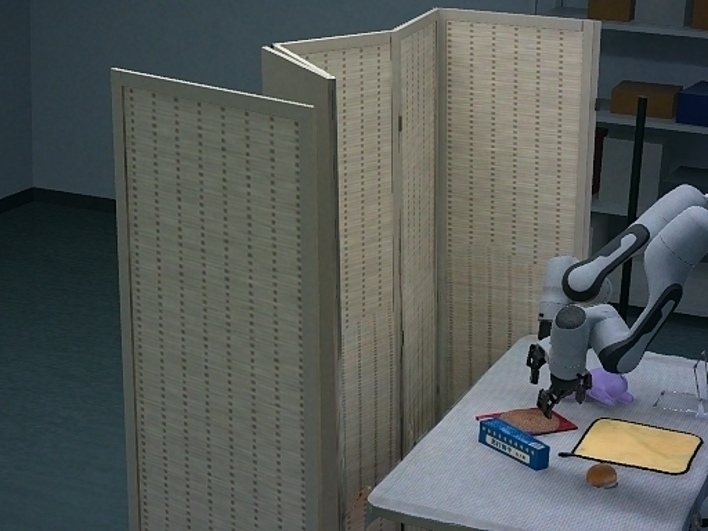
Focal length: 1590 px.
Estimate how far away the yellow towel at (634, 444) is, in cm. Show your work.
Physical size: about 28.8 cm
Edges: (582, 436), (695, 455)
Size in the image = sqrt((695 - 582)^2 + (455 - 436)^2) = 115 px
Distance = focal length * physical size / size in the image = 1590 * 28.8 / 115 = 398.2 cm
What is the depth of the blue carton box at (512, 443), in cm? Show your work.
Physical size: about 7.3 cm
Edges: (506, 456), (520, 430)
Size in the image = sqrt((520 - 506)^2 + (456 - 430)^2) = 30 px
Distance = focal length * physical size / size in the image = 1590 * 7.3 / 30 = 386.9 cm
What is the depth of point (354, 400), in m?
4.432
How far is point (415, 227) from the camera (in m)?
4.647
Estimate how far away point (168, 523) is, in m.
3.756
